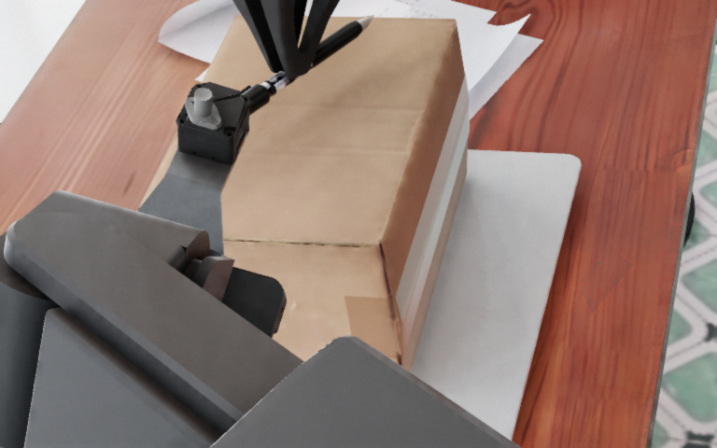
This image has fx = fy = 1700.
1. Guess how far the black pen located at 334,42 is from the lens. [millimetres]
970 millimetres
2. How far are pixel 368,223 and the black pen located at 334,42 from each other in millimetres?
139 millimetres
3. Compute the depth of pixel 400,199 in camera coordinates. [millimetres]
904 millimetres
